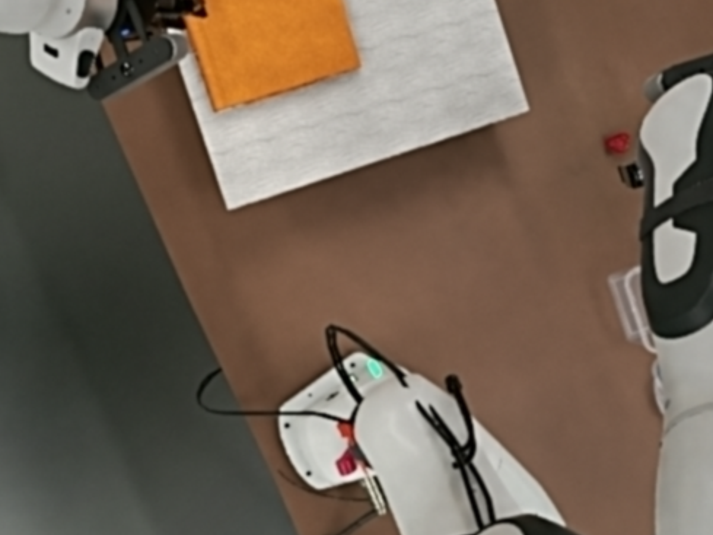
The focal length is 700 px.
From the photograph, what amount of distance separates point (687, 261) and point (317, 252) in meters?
0.646

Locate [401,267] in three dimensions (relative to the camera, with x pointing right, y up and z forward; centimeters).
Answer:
(6.4, 0.0, 108.8)

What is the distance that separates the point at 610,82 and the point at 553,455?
59.4cm

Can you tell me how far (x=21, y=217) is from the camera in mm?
1630

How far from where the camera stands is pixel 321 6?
0.940 metres

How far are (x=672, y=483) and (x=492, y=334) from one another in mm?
708

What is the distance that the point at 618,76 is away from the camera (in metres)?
1.159

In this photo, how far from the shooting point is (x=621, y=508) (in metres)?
1.167

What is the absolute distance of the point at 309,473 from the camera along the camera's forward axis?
1.044m

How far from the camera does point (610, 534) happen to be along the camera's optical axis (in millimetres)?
1163

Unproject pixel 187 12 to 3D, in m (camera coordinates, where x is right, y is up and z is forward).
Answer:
(-0.201, 0.299, 0.797)

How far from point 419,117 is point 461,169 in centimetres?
15.0

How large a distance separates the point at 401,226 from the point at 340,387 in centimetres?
26.2

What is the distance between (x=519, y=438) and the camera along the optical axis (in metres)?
1.130

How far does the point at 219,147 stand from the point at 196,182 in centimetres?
11.0

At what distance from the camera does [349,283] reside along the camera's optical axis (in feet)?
3.513

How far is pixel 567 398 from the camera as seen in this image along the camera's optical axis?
3.761 ft

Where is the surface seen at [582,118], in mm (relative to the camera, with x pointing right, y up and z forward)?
(346, 234, 1147)
